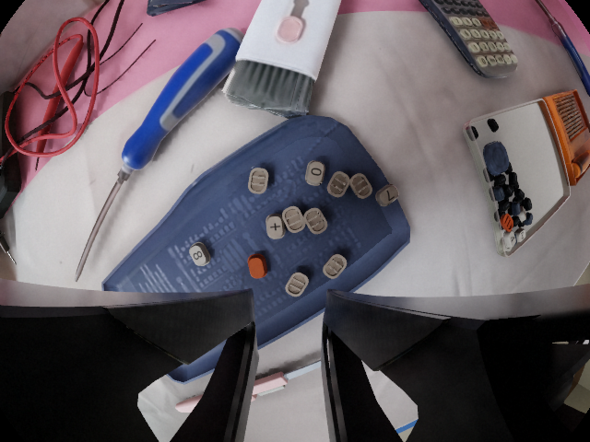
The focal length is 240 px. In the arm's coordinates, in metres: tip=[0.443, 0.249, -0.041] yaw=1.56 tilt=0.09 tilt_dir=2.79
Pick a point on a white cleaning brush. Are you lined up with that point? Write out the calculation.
White cleaning brush: pixel (279, 32)
Going straight down, the gripper lands at: (287, 275)
Gap right in the picture ~ -0.003 m
Gap up in the picture ~ 0.110 m
Picture right, in the arm's axes = (cos(yaw), sin(yaw)) = (cos(1.56), sin(1.56)) = (0.011, 1.000)
Picture up, in the arm's axes = (-sin(yaw), cos(yaw)) = (-1.000, 0.011)
Move = gap right * picture right + gap up * picture up = -0.003 * (0.011, 1.000) + 0.110 * (-1.000, 0.011) = (-0.110, -0.002) m
New position = tip + move = (0.443, 0.249) + (-0.110, -0.002) = (0.333, 0.247) m
Length of the move = sqrt((-0.110)**2 + (-0.002)**2) = 0.110 m
Lined up (within 0.02 m)? 0.110 >= 0.02, so no
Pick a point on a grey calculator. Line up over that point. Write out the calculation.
Grey calculator: pixel (466, 30)
Going straight down, the gripper lands at: (287, 275)
Gap right in the picture ~ 0.122 m
Gap up in the picture ~ 0.158 m
Picture right, in the arm's axes = (cos(yaw), sin(yaw)) = (cos(1.56), sin(1.56)) = (0.011, 1.000)
Picture up, in the arm's axes = (-sin(yaw), cos(yaw)) = (-1.000, 0.011)
Move = gap right * picture right + gap up * picture up = 0.122 * (0.011, 1.000) + 0.158 * (-1.000, 0.011) = (-0.157, 0.124) m
New position = tip + move = (0.443, 0.249) + (-0.157, 0.124) = (0.286, 0.373) m
Length of the move = sqrt((-0.157)**2 + 0.124**2) = 0.200 m
Lined up before moving (within 0.02 m)? 0.200 >= 0.02, so no
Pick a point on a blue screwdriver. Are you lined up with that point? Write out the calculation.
Blue screwdriver: pixel (217, 56)
Going straight down, the gripper lands at: (287, 275)
Gap right in the picture ~ -0.033 m
Gap up in the picture ~ 0.105 m
Picture right, in the arm's axes = (cos(yaw), sin(yaw)) = (cos(1.56), sin(1.56)) = (0.011, 1.000)
Picture up, in the arm's axes = (-sin(yaw), cos(yaw)) = (-1.000, 0.011)
Move = gap right * picture right + gap up * picture up = -0.033 * (0.011, 1.000) + 0.105 * (-1.000, 0.011) = (-0.105, -0.032) m
New position = tip + move = (0.443, 0.249) + (-0.105, -0.032) = (0.338, 0.217) m
Length of the move = sqrt((-0.105)**2 + (-0.032)**2) = 0.110 m
Lined up (within 0.02 m)? 0.110 >= 0.02, so no
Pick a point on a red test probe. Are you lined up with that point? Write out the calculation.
Red test probe: pixel (66, 72)
Going straight down, the gripper lands at: (287, 275)
Gap right in the picture ~ -0.168 m
Gap up in the picture ~ 0.139 m
Picture right, in the arm's axes = (cos(yaw), sin(yaw)) = (cos(1.56), sin(1.56)) = (0.011, 1.000)
Picture up, in the arm's axes = (-sin(yaw), cos(yaw)) = (-1.000, 0.011)
Move = gap right * picture right + gap up * picture up = -0.168 * (0.011, 1.000) + 0.139 * (-1.000, 0.011) = (-0.141, -0.166) m
New position = tip + move = (0.443, 0.249) + (-0.141, -0.166) = (0.302, 0.083) m
Length of the move = sqrt((-0.141)**2 + (-0.166)**2) = 0.218 m
Lined up (within 0.02 m)? 0.218 >= 0.02, so no
